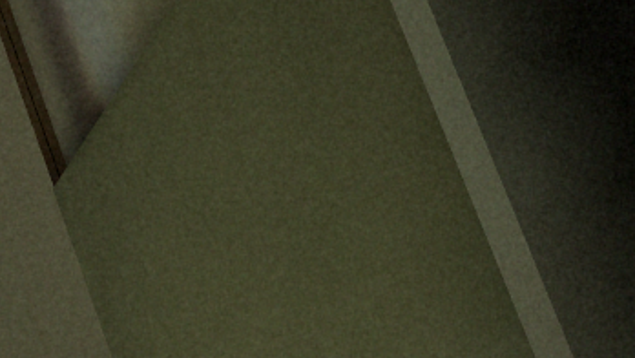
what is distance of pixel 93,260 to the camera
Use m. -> 3.57 m
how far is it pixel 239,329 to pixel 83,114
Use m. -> 1.15 m
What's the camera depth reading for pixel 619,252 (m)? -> 1.42 m
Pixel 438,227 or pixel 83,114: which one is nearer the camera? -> Pixel 438,227
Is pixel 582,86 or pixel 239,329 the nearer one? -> Pixel 582,86
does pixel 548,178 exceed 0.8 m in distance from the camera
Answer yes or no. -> Yes
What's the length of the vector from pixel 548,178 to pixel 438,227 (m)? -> 0.29 m
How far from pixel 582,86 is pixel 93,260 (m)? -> 2.37 m
